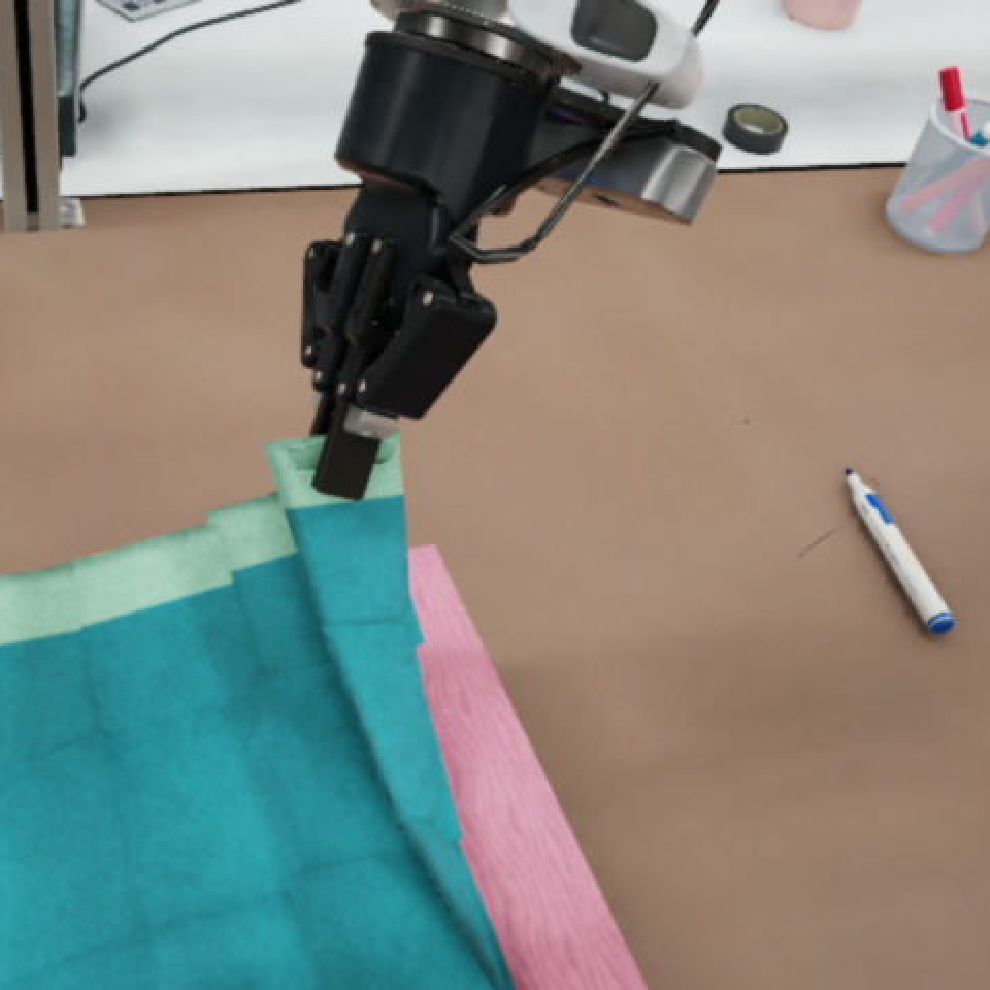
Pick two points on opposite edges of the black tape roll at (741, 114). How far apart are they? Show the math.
True span ~ 5.5 cm
Opposite edges: (725, 119), (785, 139)
Span in pixels = sqrt((785 - 725)**2 + (139 - 119)**2) = 63 px
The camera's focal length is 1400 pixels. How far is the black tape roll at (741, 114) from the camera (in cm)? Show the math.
Distance = focal length * true span / span in pixels = 1400 * 5.5 / 63 = 122.2 cm
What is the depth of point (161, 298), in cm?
99.1
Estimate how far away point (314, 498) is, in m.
0.573
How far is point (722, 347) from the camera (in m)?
1.033
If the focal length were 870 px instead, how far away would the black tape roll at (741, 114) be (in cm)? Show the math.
Distance = focal length * true span / span in pixels = 870 * 5.5 / 63 = 76.0 cm
